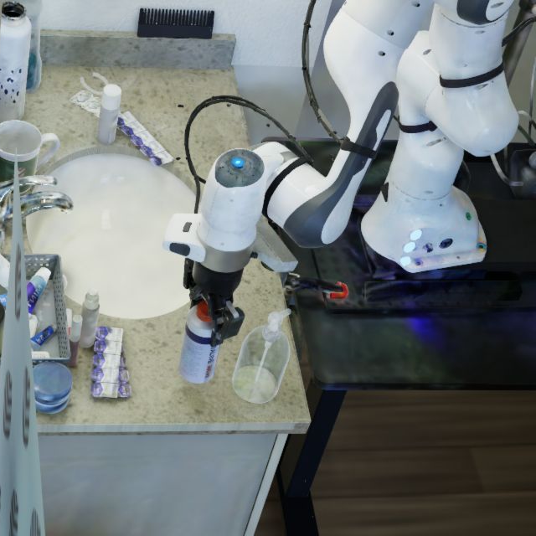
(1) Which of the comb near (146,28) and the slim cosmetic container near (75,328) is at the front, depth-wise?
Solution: The slim cosmetic container.
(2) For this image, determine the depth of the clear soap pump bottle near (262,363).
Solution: 2.34 m.
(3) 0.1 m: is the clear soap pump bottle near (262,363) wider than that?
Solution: No.
